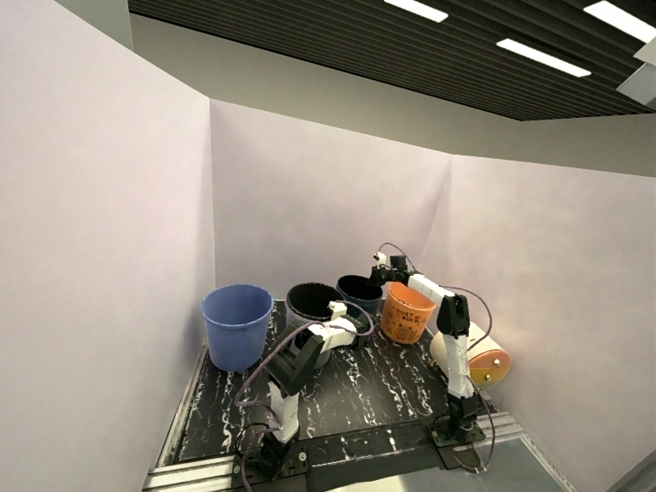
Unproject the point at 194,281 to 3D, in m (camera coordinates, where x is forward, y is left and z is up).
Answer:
(0.904, 0.514, -0.136)

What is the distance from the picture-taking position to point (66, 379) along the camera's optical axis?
12.85 inches

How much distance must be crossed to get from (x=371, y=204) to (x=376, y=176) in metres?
0.147

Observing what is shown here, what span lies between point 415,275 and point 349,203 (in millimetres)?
497

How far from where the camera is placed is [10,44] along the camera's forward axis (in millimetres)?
251

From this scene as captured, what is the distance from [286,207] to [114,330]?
2.697 ft

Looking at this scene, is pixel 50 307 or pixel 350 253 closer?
pixel 50 307

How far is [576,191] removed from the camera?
2.367 ft

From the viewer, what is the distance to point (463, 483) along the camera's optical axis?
0.694 meters

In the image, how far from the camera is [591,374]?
0.720 metres

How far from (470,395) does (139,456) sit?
93.4 cm

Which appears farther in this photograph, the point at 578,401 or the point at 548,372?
the point at 548,372

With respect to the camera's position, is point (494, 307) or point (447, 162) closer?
point (494, 307)

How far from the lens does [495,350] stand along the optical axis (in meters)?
0.880

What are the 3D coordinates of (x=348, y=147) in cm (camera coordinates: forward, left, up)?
(111.0, -9.9, 46.5)

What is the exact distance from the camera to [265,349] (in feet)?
3.337

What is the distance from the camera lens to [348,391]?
902mm
